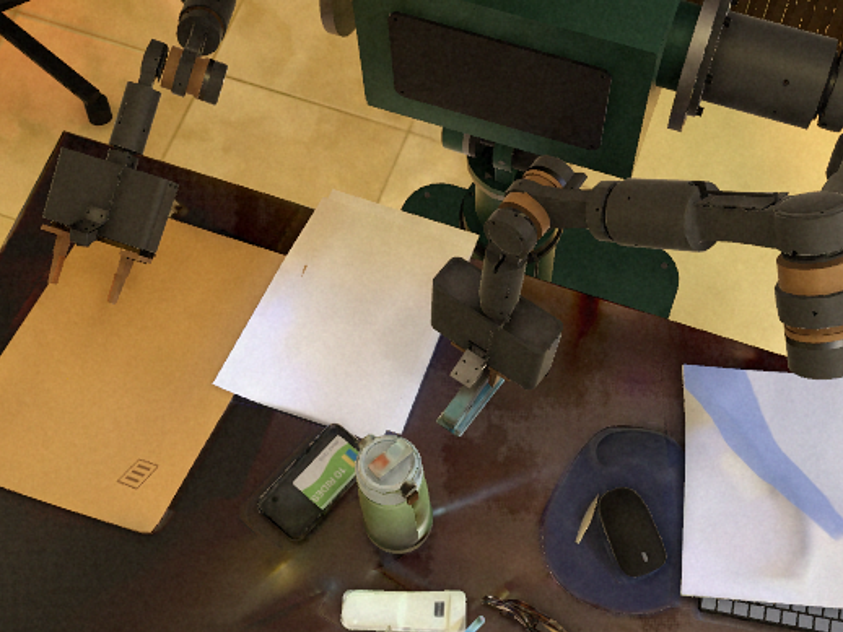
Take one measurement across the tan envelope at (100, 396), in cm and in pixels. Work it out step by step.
True size ≈ 40.9 cm
Edges: (41, 499), (198, 228)
Apparent size = √((198 - 41)² + (499 - 228)²) = 313 px
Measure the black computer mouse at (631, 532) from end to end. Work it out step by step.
True size ≈ 10.8 cm
Edges: (614, 488), (648, 573)
Apparent size = √((648 - 614)² + (573 - 488)²) = 92 px
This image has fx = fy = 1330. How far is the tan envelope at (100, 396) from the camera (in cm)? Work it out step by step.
Distance = focal length × true size / apparent size = 1330 × 40.9 / 313 = 173.8 cm
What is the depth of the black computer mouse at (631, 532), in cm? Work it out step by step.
Distance = focal length × true size / apparent size = 1330 × 10.8 / 92 = 156.1 cm
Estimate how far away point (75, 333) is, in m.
1.718
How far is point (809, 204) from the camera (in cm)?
105.4
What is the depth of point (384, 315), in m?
1.722
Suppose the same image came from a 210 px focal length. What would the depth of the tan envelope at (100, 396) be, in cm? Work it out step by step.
Distance = focal length × true size / apparent size = 210 × 40.9 / 313 = 27.4 cm
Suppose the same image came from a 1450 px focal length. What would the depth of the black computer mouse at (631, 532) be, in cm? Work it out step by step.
Distance = focal length × true size / apparent size = 1450 × 10.8 / 92 = 170.2 cm
